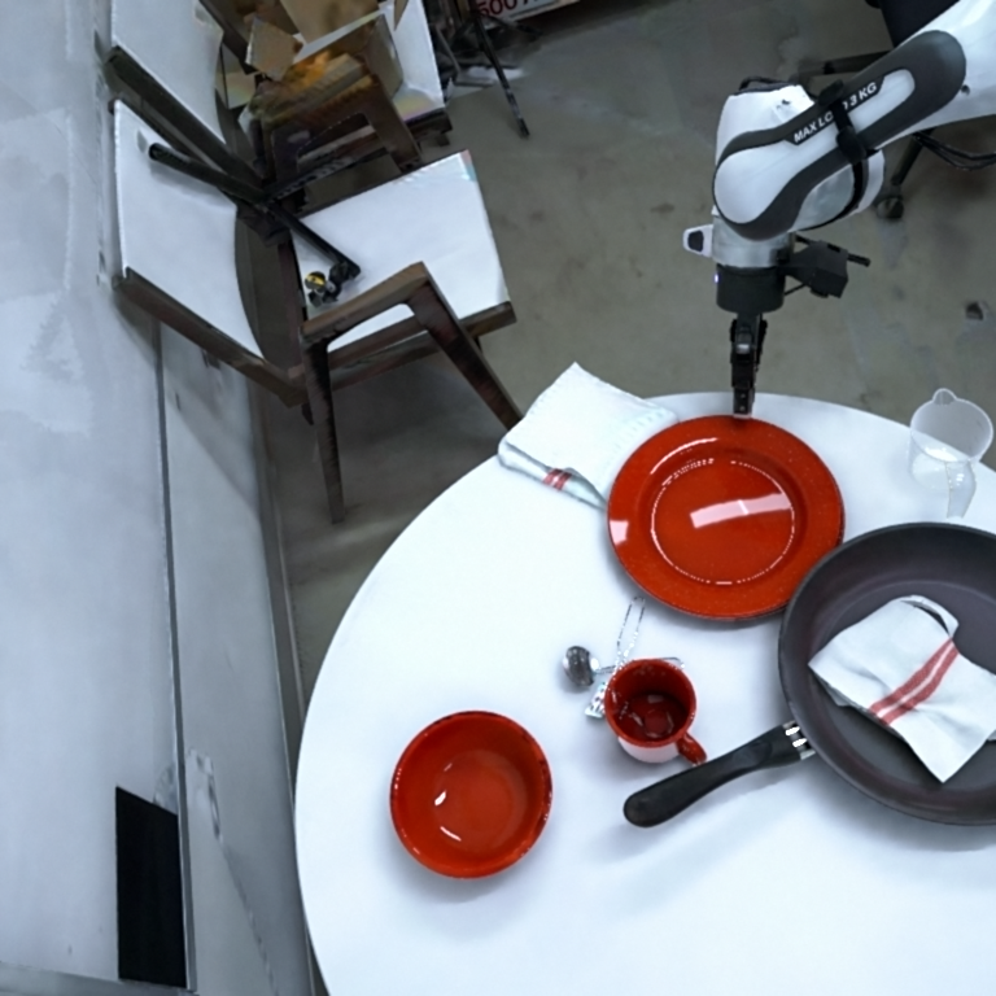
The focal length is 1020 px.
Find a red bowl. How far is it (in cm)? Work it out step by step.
Pixel: (467, 821)
Edge pixels: (411, 854), (531, 734)
Size in pixels = sqrt((531 - 411)**2 + (854 - 734)**2) = 170 px
True size ~ 16.6 cm
Distance from the camera = focal length * true size / size in pixels = 1020 * 16.6 / 170 = 99.6 cm
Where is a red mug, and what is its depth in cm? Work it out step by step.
Pixel: (647, 678)
Edge pixels: (641, 659), (661, 762)
Size in pixels = sqrt((661 - 641)**2 + (762 - 659)**2) = 105 px
True size ~ 11.2 cm
Distance from the camera = focal length * true size / size in pixels = 1020 * 11.2 / 105 = 108.8 cm
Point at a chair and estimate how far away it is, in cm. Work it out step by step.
Pixel: (161, 214)
Edge pixels: (149, 313), (507, 287)
Size in pixels = sqrt((507 - 149)**2 + (313 - 287)**2) = 359 px
True size ~ 62.0 cm
Distance from the camera = focal length * true size / size in pixels = 1020 * 62.0 / 359 = 176.2 cm
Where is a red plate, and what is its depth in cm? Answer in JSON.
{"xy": [675, 518], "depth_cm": 118.7}
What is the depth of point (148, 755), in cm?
127.1
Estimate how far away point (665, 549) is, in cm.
117.2
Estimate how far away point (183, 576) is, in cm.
158.0
